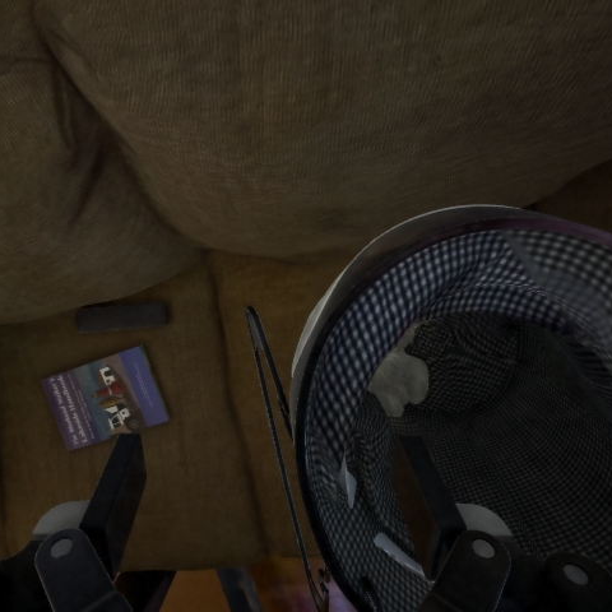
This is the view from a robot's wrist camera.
* **nearest to tool tip (the point at [27, 190] vs the point at [268, 92]):** the point at [268, 92]
* **gripper lateral delta to the point at [273, 18]:** 6 millimetres right
* **in-hand camera vertical offset from the gripper's centerline to the point at [273, 18]:** 173 millimetres up
* **forward reach from the jaw tips to the point at [273, 18]:** 261 millimetres
